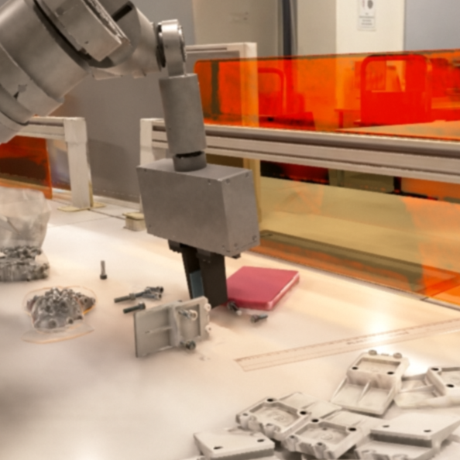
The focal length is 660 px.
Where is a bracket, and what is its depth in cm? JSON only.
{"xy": [192, 324], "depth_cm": 68.7}
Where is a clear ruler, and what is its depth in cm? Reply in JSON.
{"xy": [276, 359], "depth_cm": 64.0}
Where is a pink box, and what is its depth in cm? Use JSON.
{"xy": [276, 282], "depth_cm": 85.0}
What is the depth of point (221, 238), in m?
0.686
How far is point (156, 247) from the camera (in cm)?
108.8
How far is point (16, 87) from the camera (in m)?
0.424
